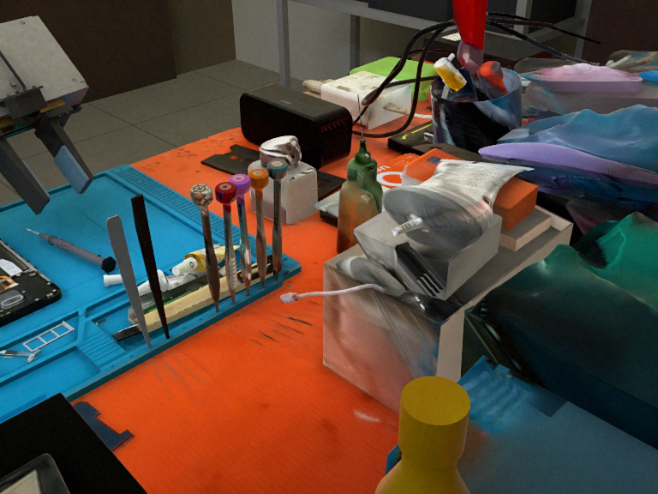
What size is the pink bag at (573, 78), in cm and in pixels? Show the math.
True span ~ 10.8 cm
Opposite edges: (523, 78), (641, 78)
Span in pixels = 641 - 523 = 118 px
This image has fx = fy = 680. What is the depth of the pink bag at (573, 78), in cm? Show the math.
Depth = focal length * true span / span in pixels = 680 * 10.8 / 118 = 62.2 cm
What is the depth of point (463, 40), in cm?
59.0
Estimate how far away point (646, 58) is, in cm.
69.2
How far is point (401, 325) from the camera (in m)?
0.424
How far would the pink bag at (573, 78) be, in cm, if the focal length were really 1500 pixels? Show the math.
Depth = focal length * true span / span in pixels = 1500 * 10.8 / 118 = 137.3 cm
